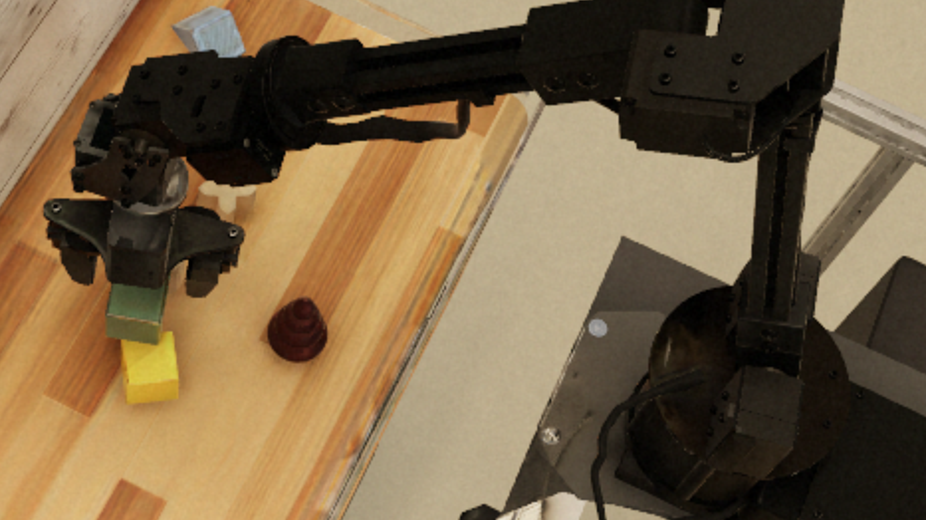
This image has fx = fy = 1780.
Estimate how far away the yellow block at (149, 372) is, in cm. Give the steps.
Real span ≈ 3.3 cm
Opposite edges: (146, 343), (153, 400)
Span in the image = sqrt((153 - 146)^2 + (400 - 343)^2) = 57 px
Depth = focal length * real span / span in the image = 1780 * 3.3 / 57 = 103.1 cm
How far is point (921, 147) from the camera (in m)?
1.146
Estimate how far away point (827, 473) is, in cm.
92.8
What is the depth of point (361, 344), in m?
1.016
